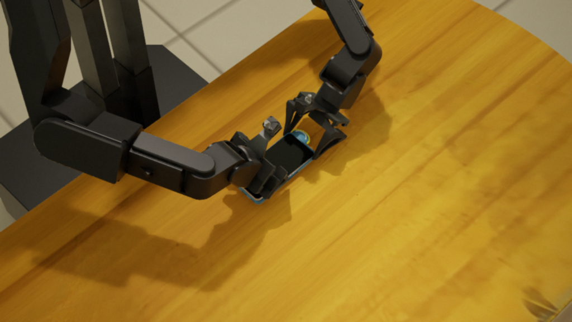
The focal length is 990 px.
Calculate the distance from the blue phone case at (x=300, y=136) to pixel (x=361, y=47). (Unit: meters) 0.23 m
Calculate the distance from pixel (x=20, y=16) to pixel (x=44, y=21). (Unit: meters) 0.04 m
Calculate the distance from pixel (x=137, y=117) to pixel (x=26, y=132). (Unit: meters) 0.37 m
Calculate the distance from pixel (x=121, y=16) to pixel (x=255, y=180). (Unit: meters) 0.55 m
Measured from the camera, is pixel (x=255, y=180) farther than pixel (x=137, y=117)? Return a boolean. false
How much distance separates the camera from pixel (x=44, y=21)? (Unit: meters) 1.67 m
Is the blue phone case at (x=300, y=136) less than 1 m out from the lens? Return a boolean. false
